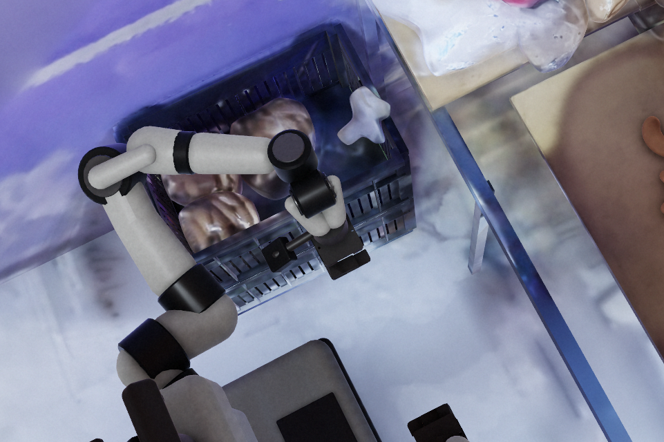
- Tell me how wide the crumpled plastic bag at <549, 26> is. [feet] Digits only.
= 0.4
- Measure the white plastic bag at <421, 5> to the crumpled plastic bag at <549, 26>, straight line. [feet] Digits only.
= 0.8
